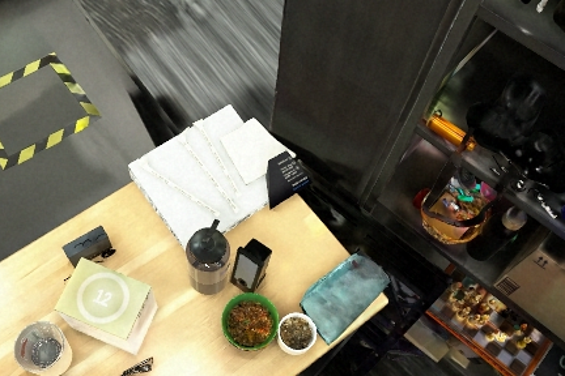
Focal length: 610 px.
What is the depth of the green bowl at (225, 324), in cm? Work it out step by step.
True size ≈ 11.8 cm
Edge pixels: (230, 341), (270, 301)
Apparent size = sqrt((270 - 230)^2 + (341 - 301)^2) = 57 px
Depth = focal length * true size / apparent size = 610 * 11.8 / 57 = 126.3 cm
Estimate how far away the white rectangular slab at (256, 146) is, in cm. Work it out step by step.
True size ≈ 11.8 cm
Edge pixels: (232, 161), (273, 137)
Apparent size = sqrt((273 - 232)^2 + (161 - 137)^2) = 48 px
Depth = focal length * true size / apparent size = 610 * 11.8 / 48 = 150.0 cm
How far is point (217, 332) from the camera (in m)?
1.313
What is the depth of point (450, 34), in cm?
115.4
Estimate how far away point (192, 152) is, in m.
1.435
